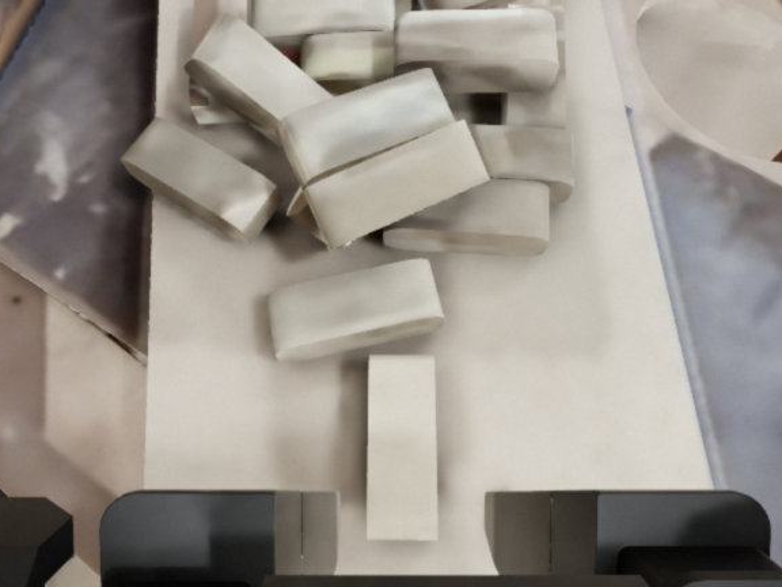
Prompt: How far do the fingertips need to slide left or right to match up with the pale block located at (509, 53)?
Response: Right by 40mm

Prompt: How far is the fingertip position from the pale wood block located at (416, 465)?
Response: 46mm

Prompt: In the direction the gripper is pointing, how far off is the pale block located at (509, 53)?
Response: 84mm

